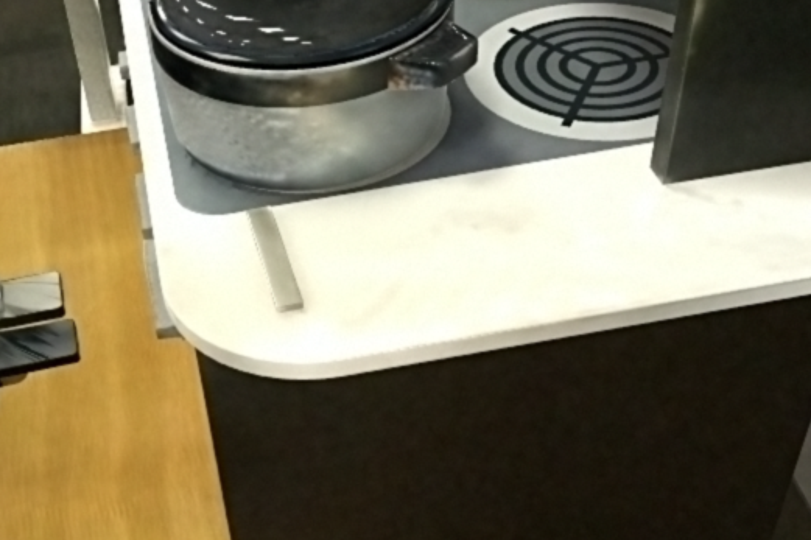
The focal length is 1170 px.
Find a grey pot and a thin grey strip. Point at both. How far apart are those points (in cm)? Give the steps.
Grey pot: pixel (366, 97), depth: about 44.5 cm
Thin grey strip: pixel (265, 220), depth: about 46.1 cm
Difference in the image plane: about 5.9 cm
Depth difference = 46.1 - 44.5 = 1.6 cm
Distance = sqrt(difference in the image plane^2 + depth difference^2) = sqrt(5.9^2 + 1.6^2) = 6.1 cm
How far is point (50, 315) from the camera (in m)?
0.50
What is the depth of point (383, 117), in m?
0.46
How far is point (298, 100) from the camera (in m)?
0.44
